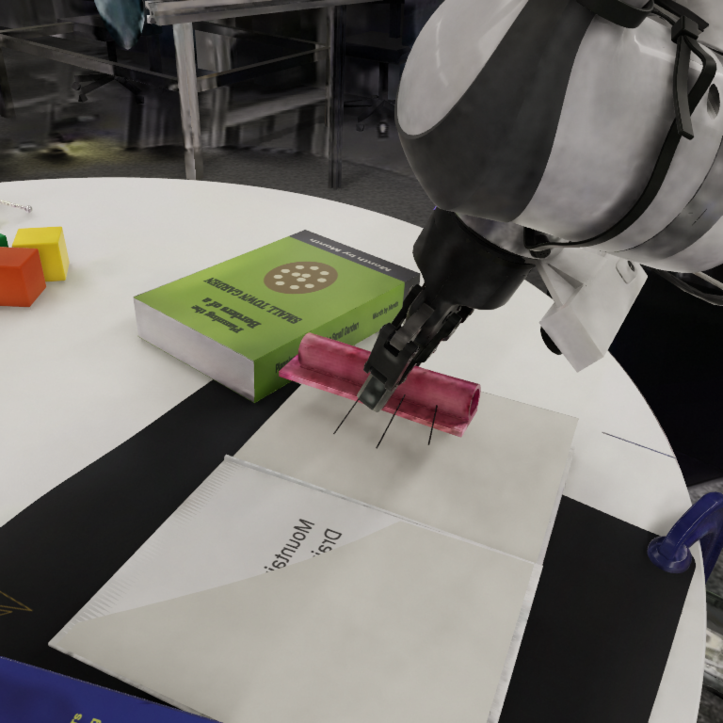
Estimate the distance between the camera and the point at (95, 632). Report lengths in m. 0.400 meters
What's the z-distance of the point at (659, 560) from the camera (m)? 0.519 meters
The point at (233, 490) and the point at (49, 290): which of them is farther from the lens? the point at (49, 290)
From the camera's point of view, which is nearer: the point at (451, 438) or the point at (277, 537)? the point at (277, 537)
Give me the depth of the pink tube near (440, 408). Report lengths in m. 0.539 meters
